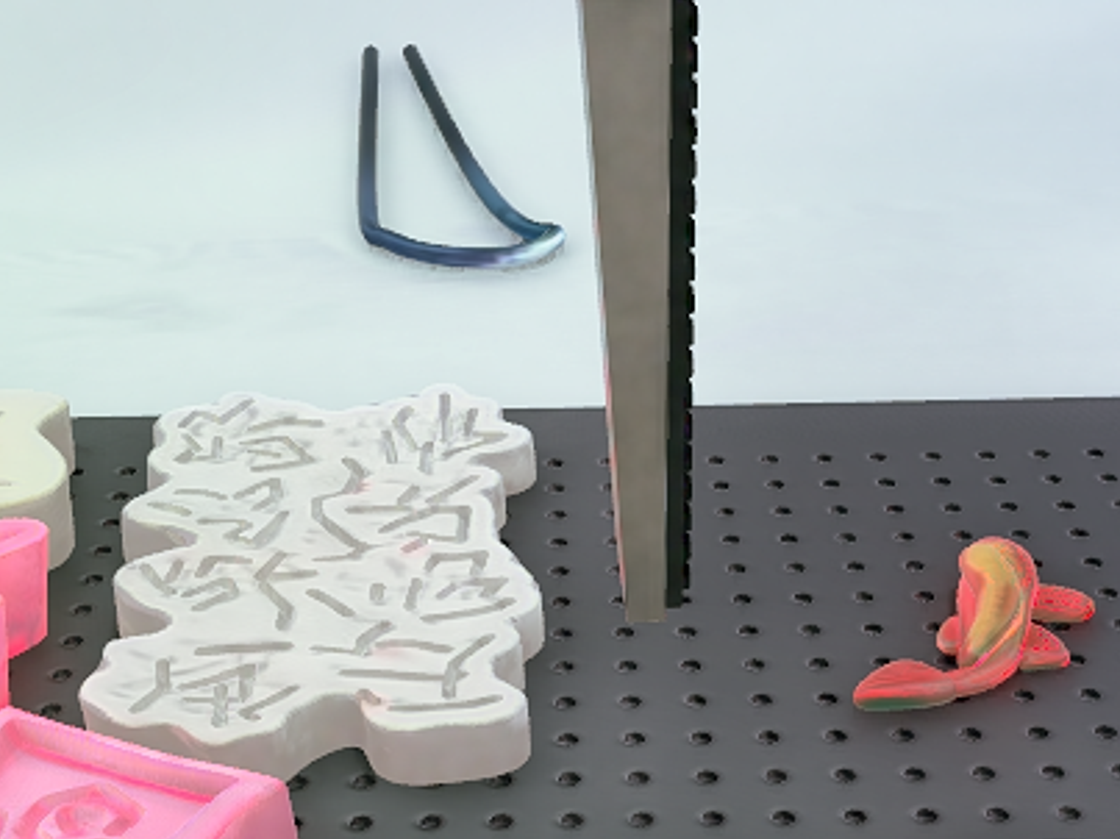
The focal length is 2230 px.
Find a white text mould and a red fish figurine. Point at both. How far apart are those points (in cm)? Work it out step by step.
White text mould: at (393, 545), depth ≈ 48.2 cm
Red fish figurine: at (993, 634), depth ≈ 44.7 cm
Gap in the image plane ≈ 12.2 cm
Depth gap = 48.2 − 44.7 = 3.5 cm
Straight-line distance = √(gap in the image plane² + depth gap²) = √(12.2² + 3.5²) = 12.7 cm
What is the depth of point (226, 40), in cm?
87.5
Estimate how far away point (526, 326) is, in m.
0.621
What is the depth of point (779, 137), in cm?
75.4
